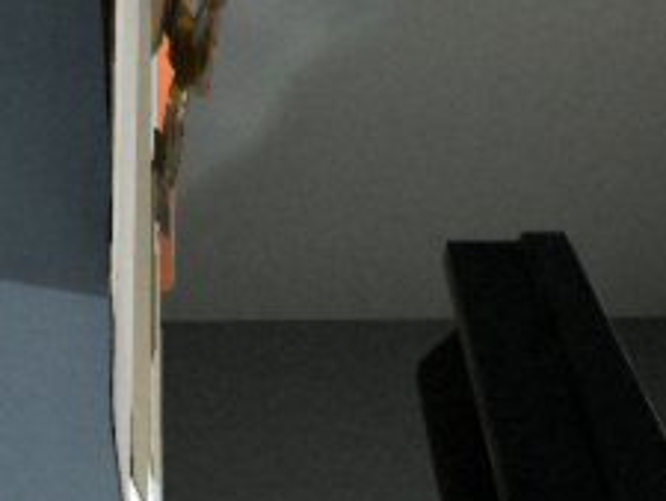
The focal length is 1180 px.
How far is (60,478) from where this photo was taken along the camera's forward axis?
0.727 feet

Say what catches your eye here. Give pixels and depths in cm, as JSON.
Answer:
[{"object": "cardboard blank", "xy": [137, 232], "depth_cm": 18.0}]

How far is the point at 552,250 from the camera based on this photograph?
0.120m

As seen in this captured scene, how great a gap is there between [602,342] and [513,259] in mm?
13

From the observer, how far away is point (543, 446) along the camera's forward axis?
10.4 cm

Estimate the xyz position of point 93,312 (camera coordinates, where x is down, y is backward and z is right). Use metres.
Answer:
(0.010, -0.181, -0.037)

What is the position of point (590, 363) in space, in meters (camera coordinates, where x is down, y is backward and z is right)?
(0.010, -0.110, 0.023)

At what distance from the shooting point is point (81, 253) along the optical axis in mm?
169

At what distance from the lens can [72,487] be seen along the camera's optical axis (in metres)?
0.225

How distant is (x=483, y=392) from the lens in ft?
0.354

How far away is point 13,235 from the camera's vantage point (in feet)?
0.540

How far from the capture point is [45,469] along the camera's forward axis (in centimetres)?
21.9

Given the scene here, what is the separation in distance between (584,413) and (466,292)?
17 mm
